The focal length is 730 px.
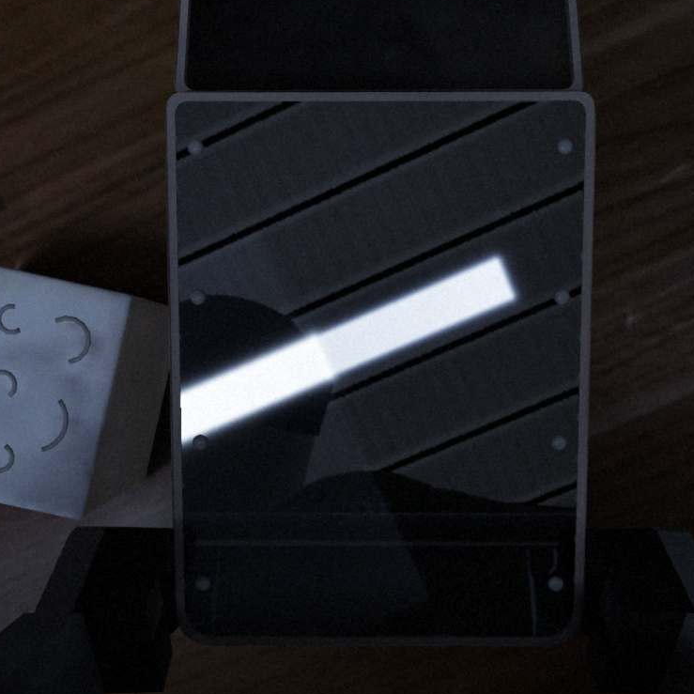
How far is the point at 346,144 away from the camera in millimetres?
106

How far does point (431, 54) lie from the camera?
113 mm

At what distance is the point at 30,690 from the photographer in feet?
0.30

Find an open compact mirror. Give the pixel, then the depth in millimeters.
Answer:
(312, 276), 107 millimeters

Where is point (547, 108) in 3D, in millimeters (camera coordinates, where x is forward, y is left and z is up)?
(105, -29, 34)

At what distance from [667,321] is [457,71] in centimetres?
13.9

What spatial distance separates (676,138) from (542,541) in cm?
16.1

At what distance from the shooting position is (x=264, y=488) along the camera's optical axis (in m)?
0.11

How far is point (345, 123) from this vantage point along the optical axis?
0.346 feet

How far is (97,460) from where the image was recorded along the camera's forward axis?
0.17 meters

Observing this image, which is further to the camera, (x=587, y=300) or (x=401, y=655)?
(x=401, y=655)

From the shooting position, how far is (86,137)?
22.0 cm

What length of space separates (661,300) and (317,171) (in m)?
0.15

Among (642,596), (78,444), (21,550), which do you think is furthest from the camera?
(21,550)

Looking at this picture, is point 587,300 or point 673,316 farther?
point 673,316

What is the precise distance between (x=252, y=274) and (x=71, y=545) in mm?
47

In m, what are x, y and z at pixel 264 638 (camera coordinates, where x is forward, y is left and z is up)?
(0.111, 0.013, -0.044)

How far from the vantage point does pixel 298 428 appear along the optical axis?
10.9 cm
